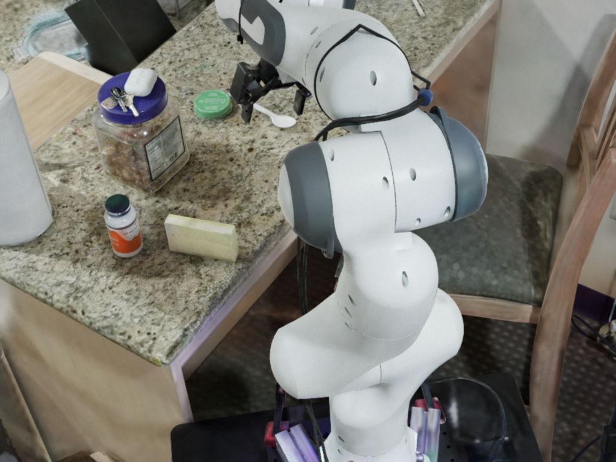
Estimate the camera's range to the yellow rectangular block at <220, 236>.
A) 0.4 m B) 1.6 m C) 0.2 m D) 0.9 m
B
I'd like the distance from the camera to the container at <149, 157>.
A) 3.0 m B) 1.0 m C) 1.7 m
C
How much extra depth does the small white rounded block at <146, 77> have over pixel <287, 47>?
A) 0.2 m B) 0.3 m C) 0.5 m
C
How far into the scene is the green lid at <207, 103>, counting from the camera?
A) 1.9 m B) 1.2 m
A
